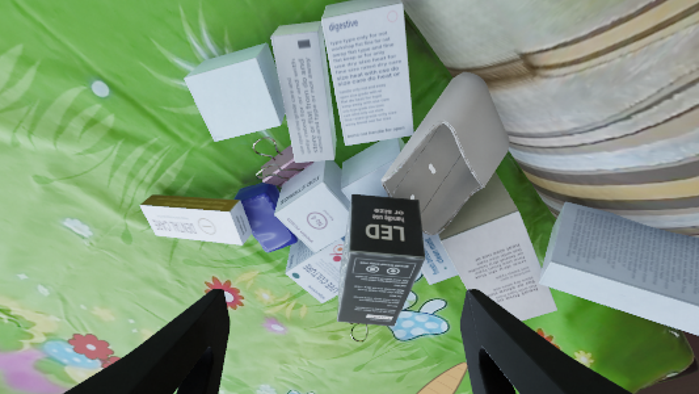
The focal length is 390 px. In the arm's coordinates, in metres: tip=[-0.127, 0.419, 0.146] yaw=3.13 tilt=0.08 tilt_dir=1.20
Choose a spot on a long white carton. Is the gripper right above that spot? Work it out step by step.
Long white carton: at (303, 108)
Spot straight below the gripper: (348, 124)
Offset right in the picture ≈ -0.026 m
Offset up in the picture ≈ 0.004 m
Picture right, in the arm's axes = (cos(yaw), sin(yaw)) = (cos(3.13), sin(3.13)) = (-1.000, 0.012)
Picture up, in the arm's axes = (-sin(yaw), cos(yaw)) = (-0.012, -1.000)
Move = offset right × picture right + offset up × picture up = -0.026 × (-1.000, 0.012) + 0.004 × (-0.012, -1.000) = (0.026, -0.004) m
New position = tip + move = (-0.127, 0.419) + (0.026, -0.004) = (-0.101, 0.415) m
Distance to move = √(0.026² + (-0.004)²) = 0.026 m
Lined up (within 0.02 m)? 0.026 ≥ 0.02, so no
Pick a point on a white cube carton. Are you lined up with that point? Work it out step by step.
White cube carton: at (241, 87)
Spot straight below the gripper: (348, 124)
Offset right in the picture ≈ -0.057 m
Offset up in the picture ≈ 0.017 m
Picture right, in the arm's axes = (cos(yaw), sin(yaw)) = (cos(3.13), sin(3.13)) = (-1.000, 0.012)
Picture up, in the arm's axes = (-sin(yaw), cos(yaw)) = (-0.012, -1.000)
Move = offset right × picture right + offset up × picture up = -0.057 × (-1.000, 0.012) + 0.017 × (-0.012, -1.000) = (0.057, -0.018) m
New position = tip + move = (-0.127, 0.419) + (0.057, -0.018) = (-0.070, 0.401) m
Distance to move = √(0.057² + (-0.018)²) = 0.060 m
Lined up (within 0.02 m)? 0.060 ≥ 0.02, so no
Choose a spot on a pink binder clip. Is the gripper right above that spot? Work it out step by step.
Pink binder clip: at (279, 171)
Spot straight below the gripper: (348, 124)
Offset right in the picture ≈ -0.046 m
Offset up in the picture ≈ -0.046 m
Picture right, in the arm's axes = (cos(yaw), sin(yaw)) = (cos(3.13), sin(3.13)) = (-1.000, 0.012)
Picture up, in the arm's axes = (-sin(yaw), cos(yaw)) = (-0.012, -1.000)
Move = offset right × picture right + offset up × picture up = -0.046 × (-1.000, 0.012) + (-0.046) × (-0.012, -1.000) = (0.047, 0.045) m
New position = tip + move = (-0.127, 0.419) + (0.047, 0.045) = (-0.080, 0.464) m
Distance to move = √(0.047² + 0.045²) = 0.065 m
Lined up (within 0.02 m)? 0.065 ≥ 0.02, so no
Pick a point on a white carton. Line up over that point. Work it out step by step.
White carton: at (380, 82)
Spot straight below the gripper: (348, 124)
Offset right in the picture ≈ 0.016 m
Offset up in the picture ≈ 0.022 m
Picture right, in the arm's axes = (cos(yaw), sin(yaw)) = (cos(3.13), sin(3.13)) = (-1.000, 0.012)
Picture up, in the arm's axes = (-sin(yaw), cos(yaw)) = (-0.012, -1.000)
Move = offset right × picture right + offset up × picture up = 0.016 × (-1.000, 0.012) + 0.022 × (-0.012, -1.000) = (-0.016, -0.022) m
New position = tip + move = (-0.127, 0.419) + (-0.016, -0.022) = (-0.143, 0.397) m
Distance to move = √((-0.016)² + (-0.022)²) = 0.027 m
Lined up already (within 0.02 m)? 0.027 ≥ 0.02, so no
